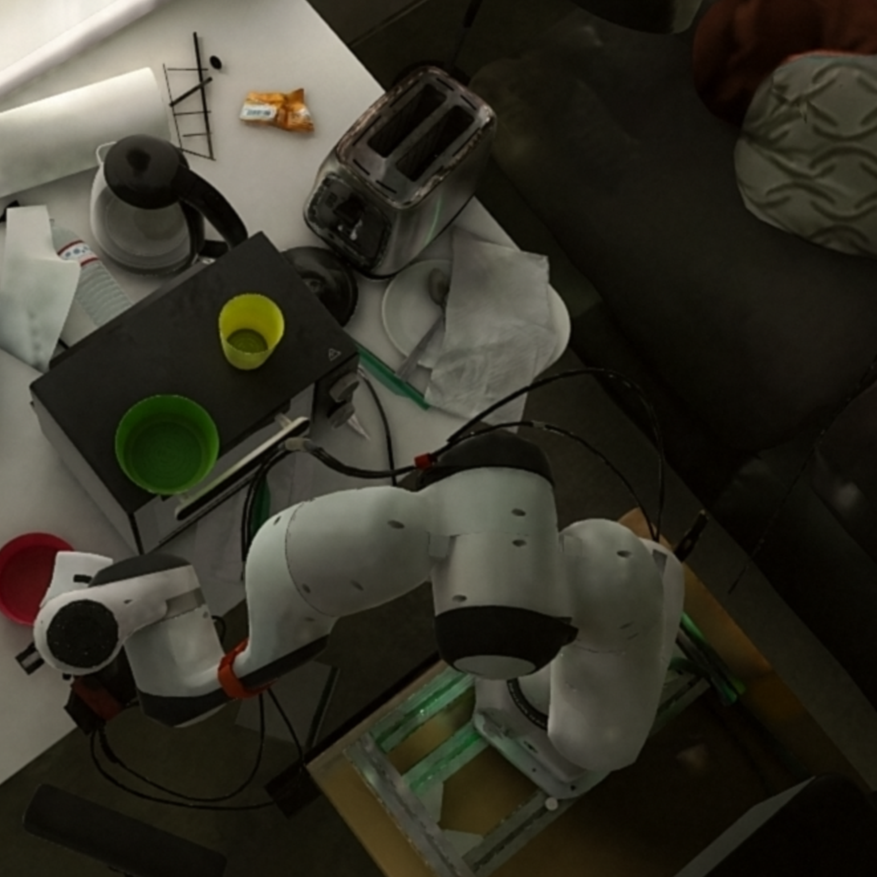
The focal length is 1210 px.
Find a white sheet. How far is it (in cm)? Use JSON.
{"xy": [507, 354], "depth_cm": 173.2}
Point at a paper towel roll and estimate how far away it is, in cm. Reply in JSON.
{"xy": [72, 117], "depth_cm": 165.9}
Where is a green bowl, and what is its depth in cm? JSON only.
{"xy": [153, 434], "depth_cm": 144.8}
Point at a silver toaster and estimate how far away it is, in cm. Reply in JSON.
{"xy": [382, 190], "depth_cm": 159.8}
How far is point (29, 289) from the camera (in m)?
1.66
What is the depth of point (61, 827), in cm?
100.0
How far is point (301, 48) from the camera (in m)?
1.85
